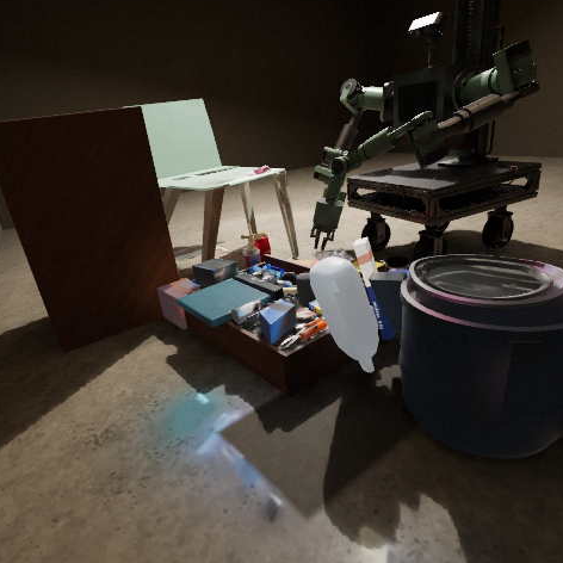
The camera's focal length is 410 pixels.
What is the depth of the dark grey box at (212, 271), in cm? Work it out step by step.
True span ≈ 16.8 cm
Edge pixels: (194, 277), (237, 265)
Apparent span = √((237 − 194)² + (277 − 265)²) = 45 px
Distance = focal length × true span ÷ apparent span = 410 × 16.8 ÷ 45 = 153.1 cm
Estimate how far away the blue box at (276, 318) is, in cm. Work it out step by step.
True span ≈ 11.9 cm
Edge pixels: (261, 331), (294, 304)
Apparent span = √((294 − 261)² + (331 − 304)²) = 43 px
Distance = focal length × true span ÷ apparent span = 410 × 11.9 ÷ 43 = 113.5 cm
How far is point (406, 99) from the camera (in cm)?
167.1
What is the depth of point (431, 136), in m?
1.159
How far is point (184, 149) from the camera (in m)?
2.264
